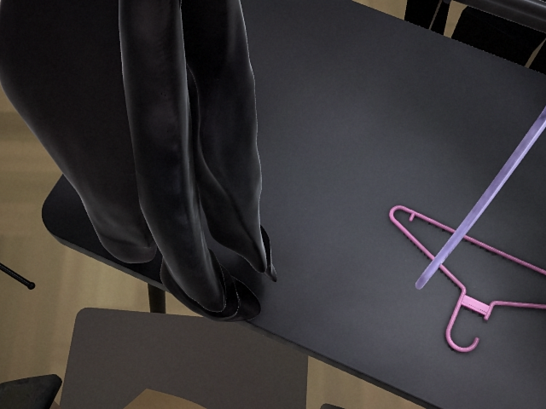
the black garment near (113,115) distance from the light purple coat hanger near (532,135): 46 cm
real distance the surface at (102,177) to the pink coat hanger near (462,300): 65 cm
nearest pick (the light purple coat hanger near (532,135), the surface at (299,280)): the light purple coat hanger near (532,135)
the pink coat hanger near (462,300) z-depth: 127 cm
